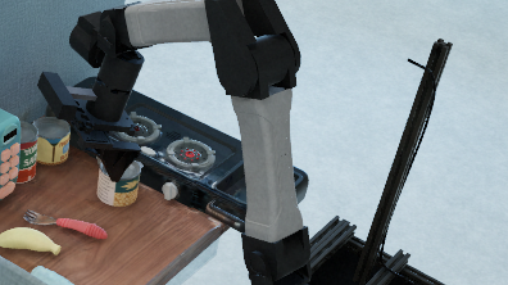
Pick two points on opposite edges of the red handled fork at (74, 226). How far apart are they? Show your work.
True span ≈ 13.3 cm
Opposite edges: (24, 215), (106, 233)
Span in the image = sqrt((106 - 24)^2 + (233 - 215)^2) = 84 px
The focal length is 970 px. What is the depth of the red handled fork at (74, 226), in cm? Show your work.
Depth = focal length * true span / span in the image = 970 * 13.3 / 84 = 153.6 cm
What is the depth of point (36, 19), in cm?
162.1
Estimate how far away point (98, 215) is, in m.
1.552
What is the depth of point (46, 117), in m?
1.650
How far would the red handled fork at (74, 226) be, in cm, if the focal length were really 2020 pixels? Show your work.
Depth = focal length * true span / span in the image = 2020 * 13.3 / 84 = 319.8 cm
